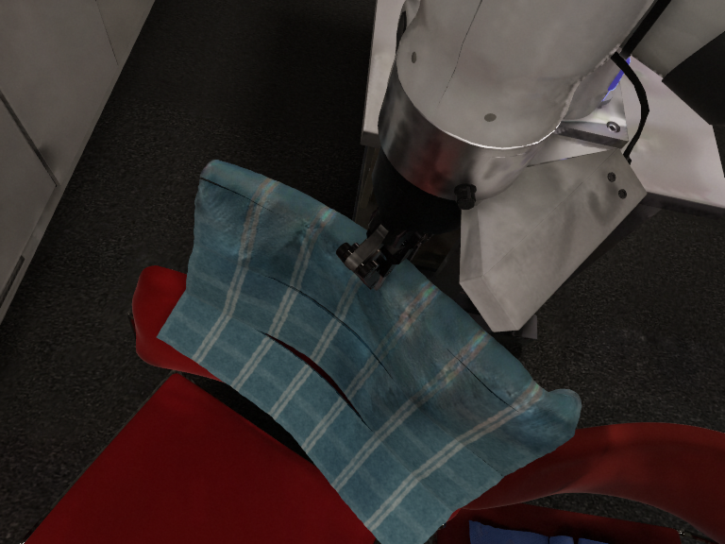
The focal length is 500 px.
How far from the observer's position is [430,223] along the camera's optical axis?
0.31 metres

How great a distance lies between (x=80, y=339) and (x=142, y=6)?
108.2 centimetres

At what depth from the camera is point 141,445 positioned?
79.5 cm

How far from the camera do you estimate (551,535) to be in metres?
0.84

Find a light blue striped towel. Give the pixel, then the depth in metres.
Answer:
(471, 409), 0.431 metres

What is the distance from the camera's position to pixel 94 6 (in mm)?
1319

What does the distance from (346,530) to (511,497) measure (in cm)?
29.6

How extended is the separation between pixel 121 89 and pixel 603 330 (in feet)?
5.63

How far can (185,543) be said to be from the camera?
0.74m

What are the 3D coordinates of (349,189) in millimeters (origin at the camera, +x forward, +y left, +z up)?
(1603, 41, 266)

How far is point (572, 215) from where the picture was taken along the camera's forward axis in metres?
0.28

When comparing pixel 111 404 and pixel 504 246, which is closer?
pixel 504 246

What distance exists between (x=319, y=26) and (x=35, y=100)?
1114 mm

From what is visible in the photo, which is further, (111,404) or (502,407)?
(111,404)

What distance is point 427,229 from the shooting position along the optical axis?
313 mm

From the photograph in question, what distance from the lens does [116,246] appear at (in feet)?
4.56

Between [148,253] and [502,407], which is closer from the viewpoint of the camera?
[502,407]

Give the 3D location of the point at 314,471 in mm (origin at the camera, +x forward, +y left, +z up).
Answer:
(833, 80, -333)
